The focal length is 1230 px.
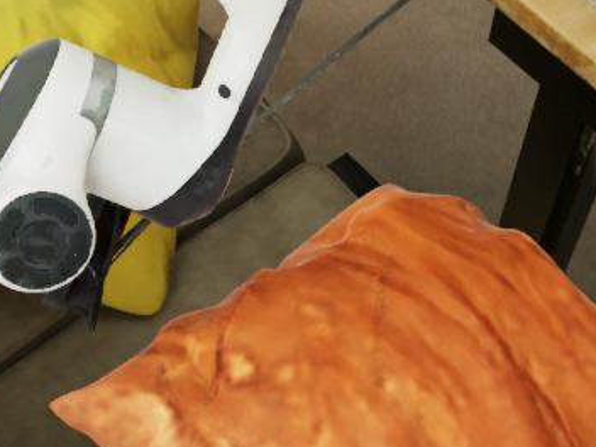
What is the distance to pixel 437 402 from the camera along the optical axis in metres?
0.892

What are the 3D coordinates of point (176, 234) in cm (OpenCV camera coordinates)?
(-13.6, 1.2, 136.9)

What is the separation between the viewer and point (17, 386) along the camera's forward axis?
1268mm

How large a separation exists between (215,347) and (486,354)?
202 mm

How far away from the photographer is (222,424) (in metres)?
0.883

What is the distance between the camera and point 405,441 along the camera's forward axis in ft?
2.891

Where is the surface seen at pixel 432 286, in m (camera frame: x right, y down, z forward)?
(0.103, 0.049, 0.947)

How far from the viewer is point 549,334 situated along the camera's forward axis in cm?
94.8

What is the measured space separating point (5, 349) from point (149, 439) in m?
0.436

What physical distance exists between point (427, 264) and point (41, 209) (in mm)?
314

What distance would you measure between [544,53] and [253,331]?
0.475 m

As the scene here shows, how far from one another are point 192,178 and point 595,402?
35.0 centimetres

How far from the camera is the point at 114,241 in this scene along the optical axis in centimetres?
99.9

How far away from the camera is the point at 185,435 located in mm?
887

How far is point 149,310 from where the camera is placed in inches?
51.13

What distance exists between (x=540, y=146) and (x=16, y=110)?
0.647m

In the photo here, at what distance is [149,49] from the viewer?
4.535 feet

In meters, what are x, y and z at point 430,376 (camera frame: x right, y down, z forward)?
(0.097, 0.112, 0.900)
